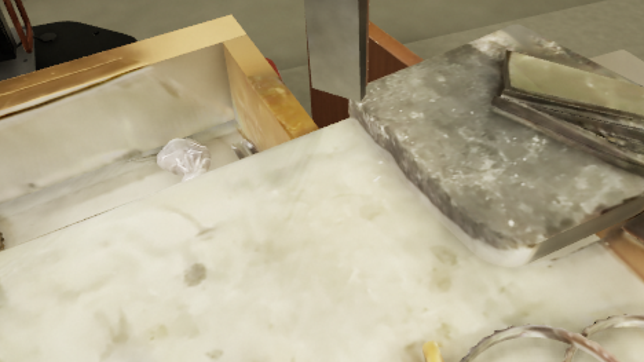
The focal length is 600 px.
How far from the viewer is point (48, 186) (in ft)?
1.528

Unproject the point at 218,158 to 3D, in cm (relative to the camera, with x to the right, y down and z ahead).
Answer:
(-7.9, -2.0, 47.7)

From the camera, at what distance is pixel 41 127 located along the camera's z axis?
0.418 meters

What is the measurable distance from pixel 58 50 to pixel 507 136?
103.9cm

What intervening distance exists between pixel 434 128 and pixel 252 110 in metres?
0.197

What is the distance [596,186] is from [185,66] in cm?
30.2

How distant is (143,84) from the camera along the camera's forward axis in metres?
0.431

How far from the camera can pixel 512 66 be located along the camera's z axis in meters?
0.275

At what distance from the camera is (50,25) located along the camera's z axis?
1165mm

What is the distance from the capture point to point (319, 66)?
0.563 feet

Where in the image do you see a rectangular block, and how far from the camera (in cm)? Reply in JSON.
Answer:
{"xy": [592, 97], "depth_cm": 25.7}

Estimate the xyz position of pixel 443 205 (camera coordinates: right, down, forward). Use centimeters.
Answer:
(5.1, 0.9, 24.2)

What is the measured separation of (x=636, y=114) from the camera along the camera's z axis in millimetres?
249

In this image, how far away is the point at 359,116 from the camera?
28.2 cm

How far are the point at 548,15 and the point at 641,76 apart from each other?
78.3cm
